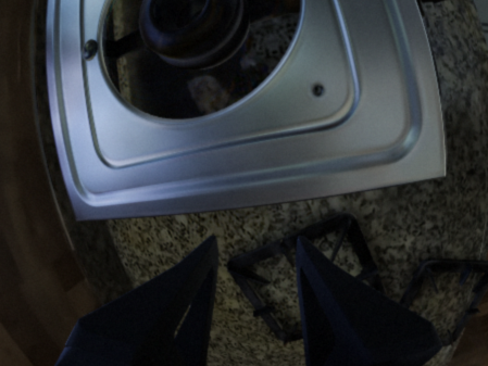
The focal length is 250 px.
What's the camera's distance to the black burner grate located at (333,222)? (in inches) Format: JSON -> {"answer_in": 10.5}
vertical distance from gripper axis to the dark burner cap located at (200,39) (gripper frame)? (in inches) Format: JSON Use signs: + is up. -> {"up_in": 3.8}
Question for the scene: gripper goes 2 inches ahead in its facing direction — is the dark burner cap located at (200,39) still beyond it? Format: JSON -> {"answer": true}
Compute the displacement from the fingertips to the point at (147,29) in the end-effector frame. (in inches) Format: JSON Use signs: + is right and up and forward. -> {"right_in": -3.1, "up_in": 4.3, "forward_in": 3.4}
